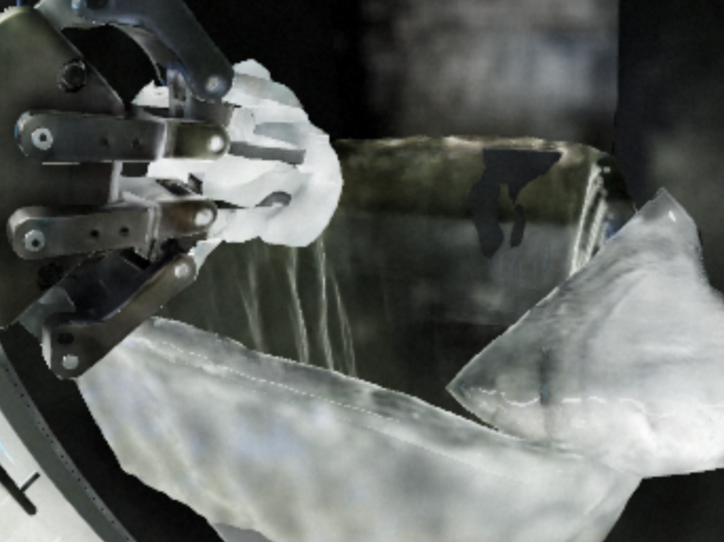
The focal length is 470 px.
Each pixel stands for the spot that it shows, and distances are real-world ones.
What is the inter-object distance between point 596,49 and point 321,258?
0.453m

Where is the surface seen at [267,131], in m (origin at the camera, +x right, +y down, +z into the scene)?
(-0.039, -0.056, 0.180)

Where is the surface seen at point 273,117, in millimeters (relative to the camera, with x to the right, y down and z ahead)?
(-37, -63, 182)

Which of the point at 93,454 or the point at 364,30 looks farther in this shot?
the point at 364,30

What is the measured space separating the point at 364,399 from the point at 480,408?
0.149 ft

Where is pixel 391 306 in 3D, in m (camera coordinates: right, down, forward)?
(0.038, 0.046, 0.597)

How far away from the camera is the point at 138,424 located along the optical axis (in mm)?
223

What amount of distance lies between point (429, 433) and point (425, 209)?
0.402 m

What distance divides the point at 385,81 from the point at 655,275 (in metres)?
0.557

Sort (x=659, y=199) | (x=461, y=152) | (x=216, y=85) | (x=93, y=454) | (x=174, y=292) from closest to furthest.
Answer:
(x=216, y=85) → (x=174, y=292) → (x=659, y=199) → (x=93, y=454) → (x=461, y=152)

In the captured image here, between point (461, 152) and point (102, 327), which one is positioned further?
point (461, 152)

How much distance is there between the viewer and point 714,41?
0.196 metres

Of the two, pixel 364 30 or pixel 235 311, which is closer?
pixel 235 311

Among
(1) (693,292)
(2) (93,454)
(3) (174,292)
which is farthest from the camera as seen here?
(2) (93,454)

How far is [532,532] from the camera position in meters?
0.156

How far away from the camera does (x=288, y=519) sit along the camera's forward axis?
21.7 centimetres

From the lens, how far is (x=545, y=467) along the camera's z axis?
0.146 m

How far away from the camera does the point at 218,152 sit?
13.6 centimetres

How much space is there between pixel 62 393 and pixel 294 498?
0.221 m

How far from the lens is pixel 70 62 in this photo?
9.3 centimetres

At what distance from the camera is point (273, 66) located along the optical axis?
20.12 inches

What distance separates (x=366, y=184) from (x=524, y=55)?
11.34 inches

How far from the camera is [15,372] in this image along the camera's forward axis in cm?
26.1
